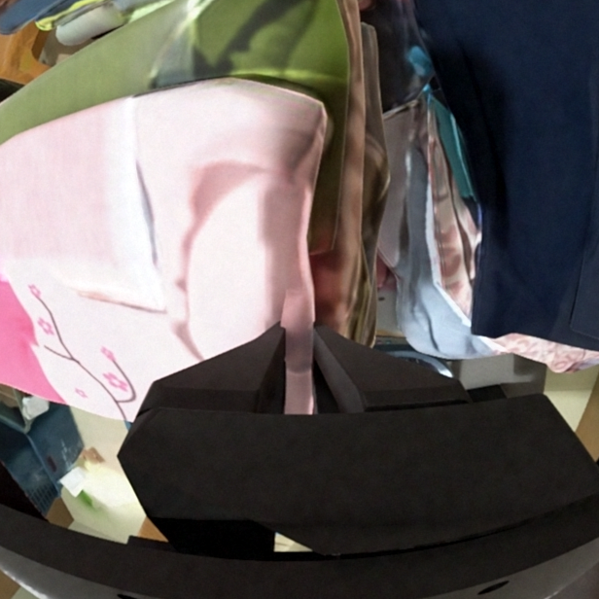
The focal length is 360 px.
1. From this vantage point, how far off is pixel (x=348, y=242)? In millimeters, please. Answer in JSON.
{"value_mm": 144}
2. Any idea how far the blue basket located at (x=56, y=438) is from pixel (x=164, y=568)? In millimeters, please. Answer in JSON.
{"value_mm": 1737}
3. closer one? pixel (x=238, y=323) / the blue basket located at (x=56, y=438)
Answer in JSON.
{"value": "pixel (x=238, y=323)"}
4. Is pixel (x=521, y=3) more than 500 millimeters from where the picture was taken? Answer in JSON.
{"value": false}
